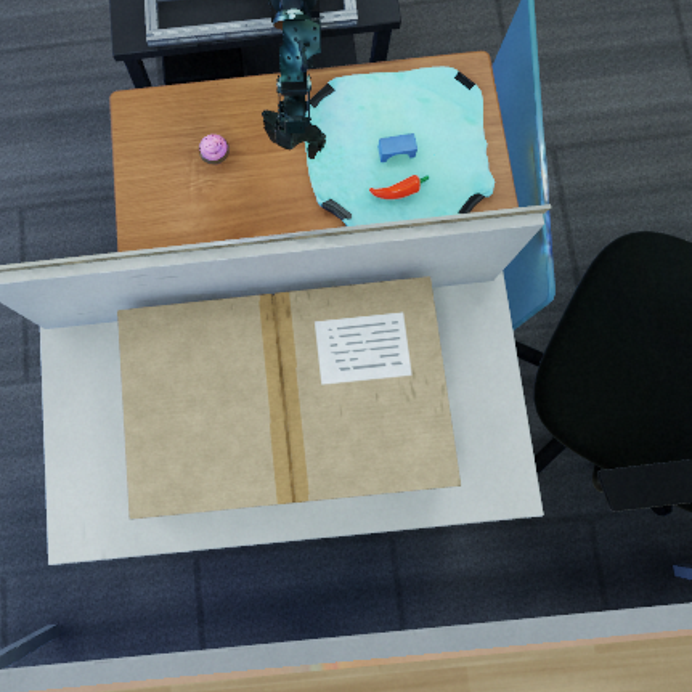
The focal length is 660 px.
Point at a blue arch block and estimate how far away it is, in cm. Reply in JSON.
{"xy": [403, 146], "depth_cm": 106.7}
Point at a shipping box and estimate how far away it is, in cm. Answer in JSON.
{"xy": [264, 439], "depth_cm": 100.1}
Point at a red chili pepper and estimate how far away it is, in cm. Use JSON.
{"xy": [405, 187], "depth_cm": 105.8}
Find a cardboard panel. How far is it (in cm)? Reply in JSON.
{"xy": [97, 257], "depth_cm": 92.0}
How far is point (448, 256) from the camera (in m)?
1.010
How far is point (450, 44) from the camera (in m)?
1.896
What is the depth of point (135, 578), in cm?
167.3
